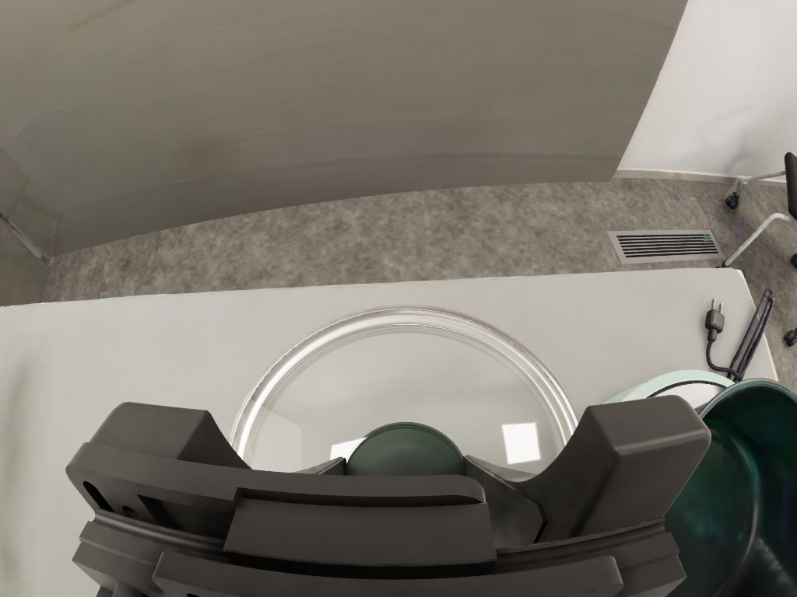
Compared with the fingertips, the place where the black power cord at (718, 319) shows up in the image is higher.
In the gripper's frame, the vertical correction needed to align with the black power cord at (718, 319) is 42 millimetres down.
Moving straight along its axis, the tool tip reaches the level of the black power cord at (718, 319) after 193 millimetres.
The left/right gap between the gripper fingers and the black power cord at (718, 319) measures 363 millimetres to the right.
